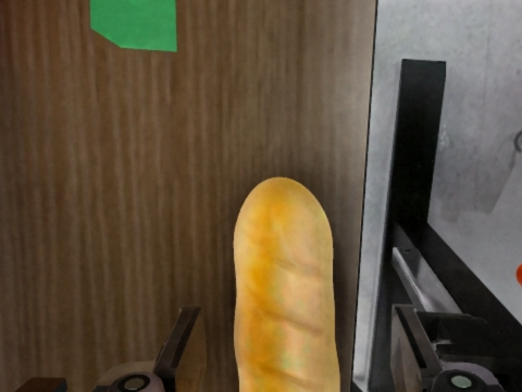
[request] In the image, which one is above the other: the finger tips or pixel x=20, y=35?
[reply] Pixel x=20, y=35
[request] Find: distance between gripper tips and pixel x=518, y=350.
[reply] 12.1 centimetres
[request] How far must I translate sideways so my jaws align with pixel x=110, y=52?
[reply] Left: 5.5 centimetres
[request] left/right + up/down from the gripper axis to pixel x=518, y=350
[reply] Right: 10.0 centimetres, down: 4.0 centimetres
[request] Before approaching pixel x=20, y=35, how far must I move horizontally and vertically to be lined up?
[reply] Left: 8.1 centimetres, up: 9.1 centimetres
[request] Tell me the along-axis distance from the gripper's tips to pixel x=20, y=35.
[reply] 0.6 centimetres
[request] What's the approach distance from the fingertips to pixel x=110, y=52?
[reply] 0.6 centimetres
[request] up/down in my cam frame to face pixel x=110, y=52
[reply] Up
